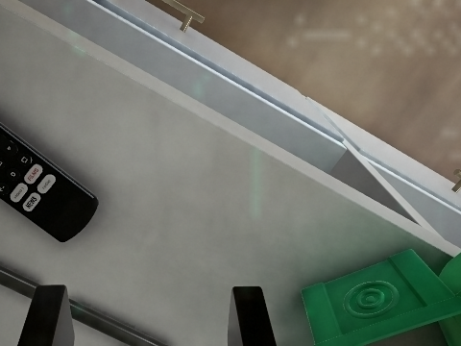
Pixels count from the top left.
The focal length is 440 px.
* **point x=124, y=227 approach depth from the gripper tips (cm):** 14.1
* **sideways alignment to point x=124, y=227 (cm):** 2.2 left
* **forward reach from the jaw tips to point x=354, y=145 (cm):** 35.5
